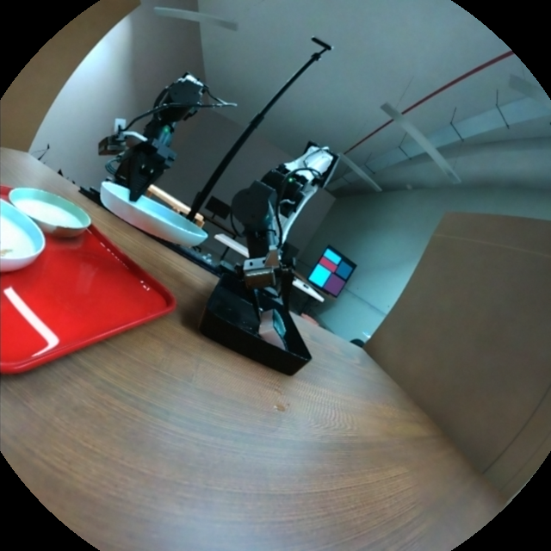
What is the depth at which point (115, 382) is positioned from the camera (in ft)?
0.45

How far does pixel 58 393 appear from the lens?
8.8 centimetres

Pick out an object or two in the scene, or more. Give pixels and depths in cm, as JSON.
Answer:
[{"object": "white plate", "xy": [142, 214], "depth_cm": 21.1}]

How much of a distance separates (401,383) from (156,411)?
0.74 metres

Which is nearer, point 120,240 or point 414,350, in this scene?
point 120,240

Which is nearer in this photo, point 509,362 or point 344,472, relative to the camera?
point 344,472

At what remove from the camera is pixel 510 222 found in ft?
1.49

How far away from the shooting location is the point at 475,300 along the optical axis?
50.1 cm

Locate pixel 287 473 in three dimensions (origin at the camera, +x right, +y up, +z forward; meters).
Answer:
(0.011, -0.177, 0.147)

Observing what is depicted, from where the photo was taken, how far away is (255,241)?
1.256 ft

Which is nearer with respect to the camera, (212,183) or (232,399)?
(232,399)

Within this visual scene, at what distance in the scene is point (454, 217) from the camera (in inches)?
28.50

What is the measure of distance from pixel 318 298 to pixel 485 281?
1717 mm

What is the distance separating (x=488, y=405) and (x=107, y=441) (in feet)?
2.35

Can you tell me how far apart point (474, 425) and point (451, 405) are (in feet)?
0.33

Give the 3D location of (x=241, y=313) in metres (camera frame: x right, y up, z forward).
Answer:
(-0.069, -0.078, 0.448)

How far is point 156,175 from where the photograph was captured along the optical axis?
33.6 centimetres

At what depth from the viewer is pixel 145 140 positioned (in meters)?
0.29
